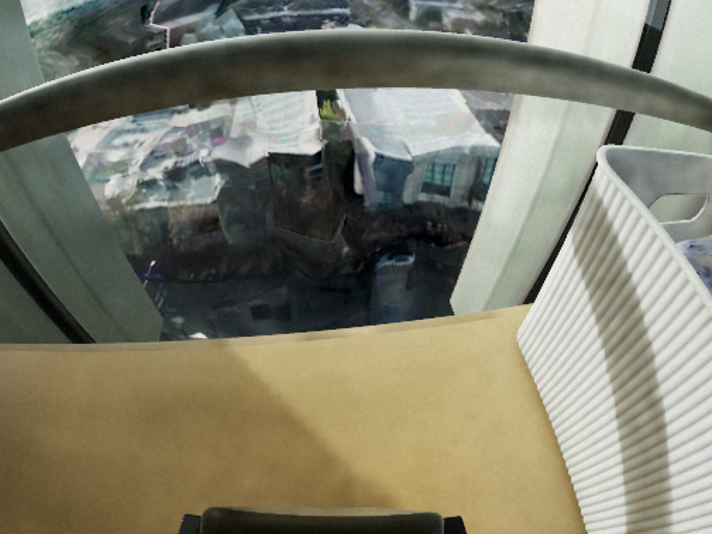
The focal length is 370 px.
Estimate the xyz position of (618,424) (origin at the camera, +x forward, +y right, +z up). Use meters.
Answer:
(0.157, 0.144, -0.085)

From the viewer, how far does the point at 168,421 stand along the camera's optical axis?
21.7 cm

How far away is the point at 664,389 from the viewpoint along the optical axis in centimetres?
12.6

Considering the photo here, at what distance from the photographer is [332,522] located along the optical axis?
0.074m

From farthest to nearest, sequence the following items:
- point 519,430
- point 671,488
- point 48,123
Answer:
point 519,430 > point 48,123 > point 671,488

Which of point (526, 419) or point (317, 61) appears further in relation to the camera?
point (526, 419)

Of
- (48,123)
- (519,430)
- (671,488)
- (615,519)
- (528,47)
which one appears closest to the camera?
(671,488)

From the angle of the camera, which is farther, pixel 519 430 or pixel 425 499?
pixel 519 430

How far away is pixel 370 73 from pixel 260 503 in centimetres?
26.2

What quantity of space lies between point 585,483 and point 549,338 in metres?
0.102

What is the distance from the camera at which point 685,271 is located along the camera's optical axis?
0.111 metres

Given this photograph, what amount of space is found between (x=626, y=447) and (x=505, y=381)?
10.9cm

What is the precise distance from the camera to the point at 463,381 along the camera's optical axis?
251 millimetres

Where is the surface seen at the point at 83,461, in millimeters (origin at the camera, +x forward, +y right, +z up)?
(187, -186, -138)

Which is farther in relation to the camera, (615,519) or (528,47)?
(528,47)

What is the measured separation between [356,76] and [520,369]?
9.10 inches

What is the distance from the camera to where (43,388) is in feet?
0.708

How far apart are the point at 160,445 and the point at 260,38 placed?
0.262m

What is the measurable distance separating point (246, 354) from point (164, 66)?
0.199m

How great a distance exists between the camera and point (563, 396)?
0.212 meters

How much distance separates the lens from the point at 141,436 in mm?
207

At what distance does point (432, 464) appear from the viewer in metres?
0.211

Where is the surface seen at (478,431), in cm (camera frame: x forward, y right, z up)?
(22.6, 8.3, -11.0)
